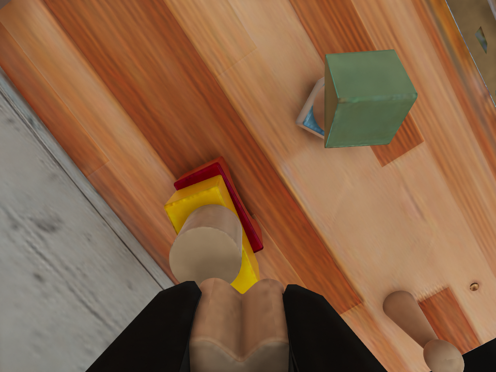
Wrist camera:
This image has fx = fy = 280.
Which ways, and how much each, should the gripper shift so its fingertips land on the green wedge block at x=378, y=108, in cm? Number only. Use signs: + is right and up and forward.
+5.2, +6.1, +4.0
